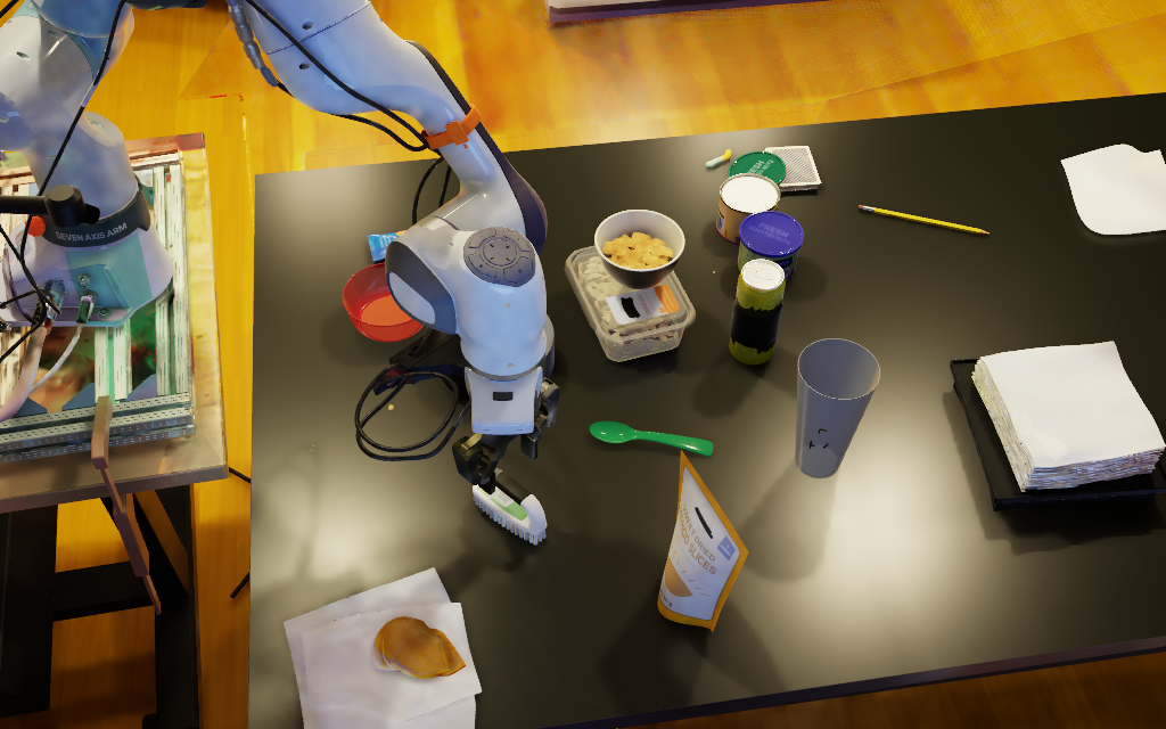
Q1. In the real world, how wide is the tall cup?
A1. About 0.08 meters, judging by the image.

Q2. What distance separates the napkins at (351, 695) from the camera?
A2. Approximately 1.41 meters.

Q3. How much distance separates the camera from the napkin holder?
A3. It's about 1.57 meters away.

